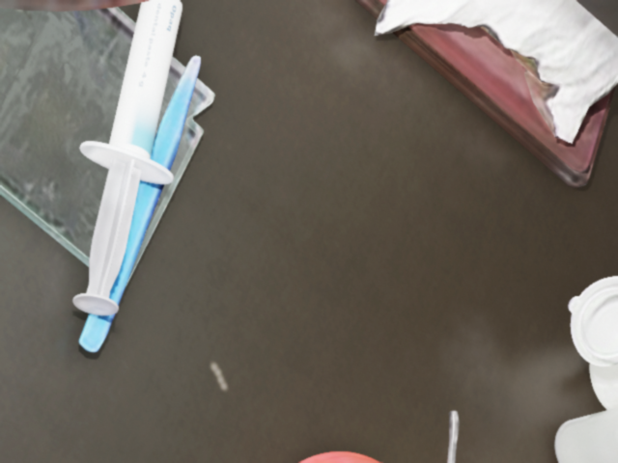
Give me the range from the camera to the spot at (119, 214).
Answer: 838 mm.
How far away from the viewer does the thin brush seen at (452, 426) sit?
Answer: 881 mm.
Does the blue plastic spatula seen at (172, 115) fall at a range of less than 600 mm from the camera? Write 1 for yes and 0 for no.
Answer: 0
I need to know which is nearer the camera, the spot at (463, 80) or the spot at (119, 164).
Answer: The spot at (119, 164).
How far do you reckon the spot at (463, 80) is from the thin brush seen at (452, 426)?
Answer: 192 mm.
